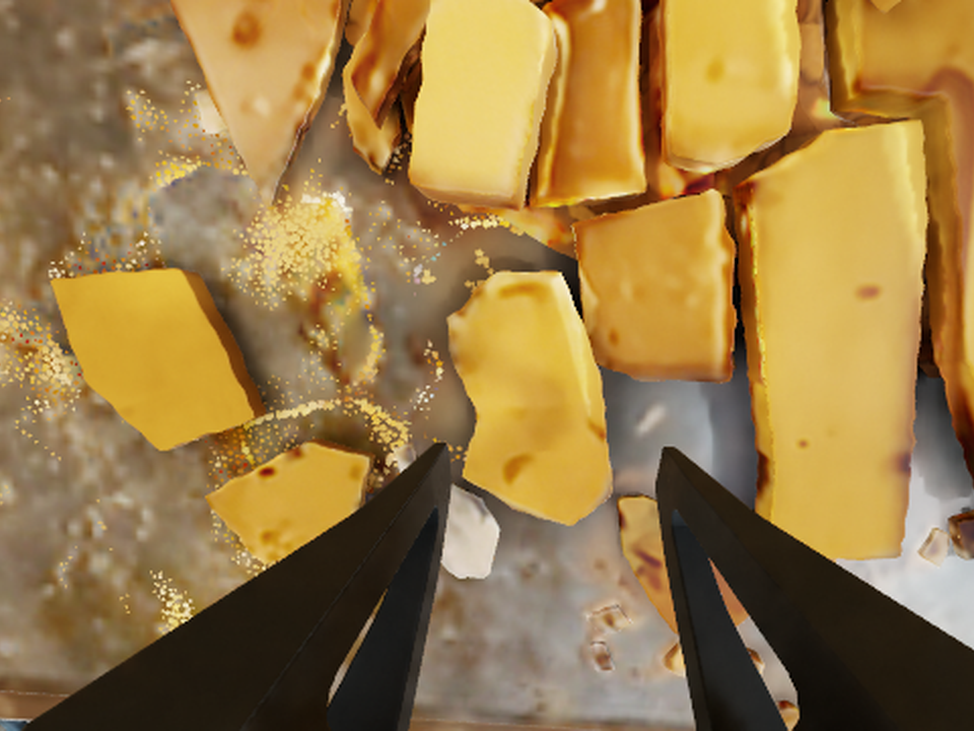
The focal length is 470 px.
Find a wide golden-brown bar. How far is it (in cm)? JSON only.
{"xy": [853, 206], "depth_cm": 12.6}
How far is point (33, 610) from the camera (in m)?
0.160
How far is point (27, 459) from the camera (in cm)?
15.4
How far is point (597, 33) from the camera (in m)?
0.130
